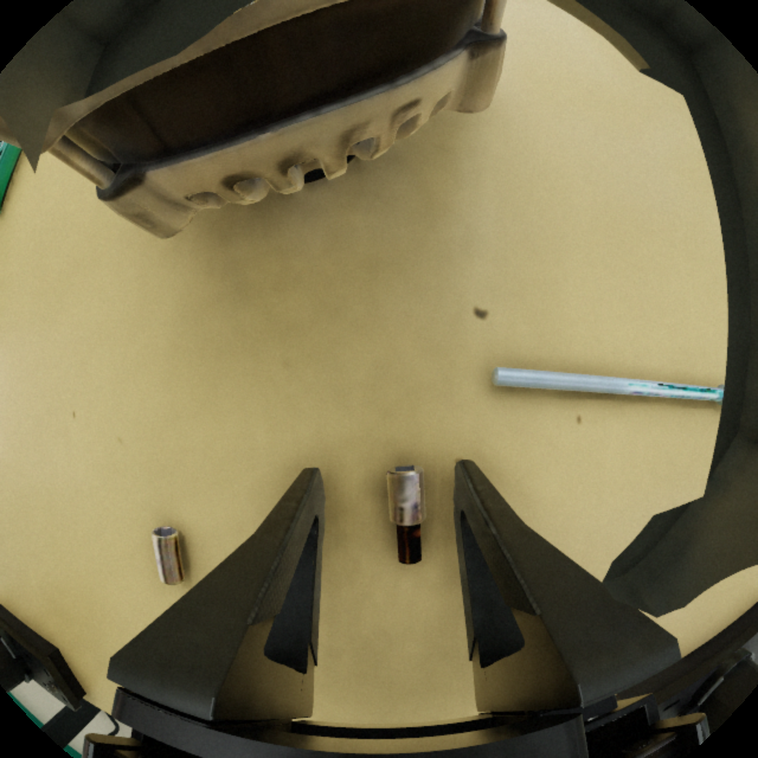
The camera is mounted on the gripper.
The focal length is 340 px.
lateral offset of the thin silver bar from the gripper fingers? Roughly 5.1 inches right for the thin silver bar.
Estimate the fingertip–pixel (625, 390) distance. It's 3.8 inches.
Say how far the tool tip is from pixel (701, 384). About 6.1 inches.
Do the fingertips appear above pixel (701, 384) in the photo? No.
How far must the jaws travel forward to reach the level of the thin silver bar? Close to 0.5 inches.
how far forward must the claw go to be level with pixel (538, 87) It's 4.6 inches.
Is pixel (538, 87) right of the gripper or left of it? Pixel (538, 87)? right.
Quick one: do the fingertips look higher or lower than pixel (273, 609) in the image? The fingertips are higher in the image.
